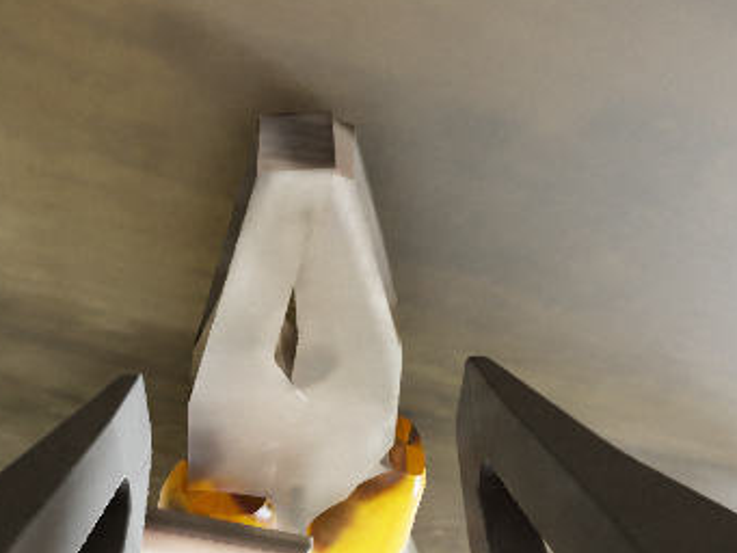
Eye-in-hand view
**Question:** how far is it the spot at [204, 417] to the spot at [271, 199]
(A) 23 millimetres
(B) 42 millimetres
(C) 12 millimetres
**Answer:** B

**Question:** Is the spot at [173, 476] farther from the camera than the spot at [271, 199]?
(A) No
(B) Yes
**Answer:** B

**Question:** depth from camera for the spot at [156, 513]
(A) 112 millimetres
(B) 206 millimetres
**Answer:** A

